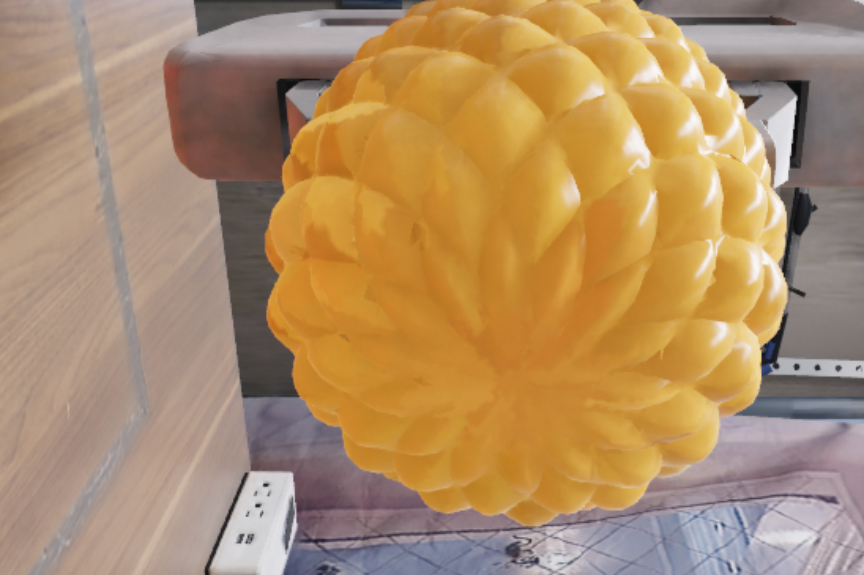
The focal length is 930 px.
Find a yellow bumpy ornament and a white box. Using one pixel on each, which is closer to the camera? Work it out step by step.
Yellow bumpy ornament: at (487, 144), depth ≈ 11.9 cm
White box: at (251, 517), depth ≈ 85.6 cm
Comparison: 11.9 < 85.6
Closer: yellow bumpy ornament
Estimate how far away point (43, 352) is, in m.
0.520
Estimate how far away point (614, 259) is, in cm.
11.8
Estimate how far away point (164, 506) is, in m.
0.705
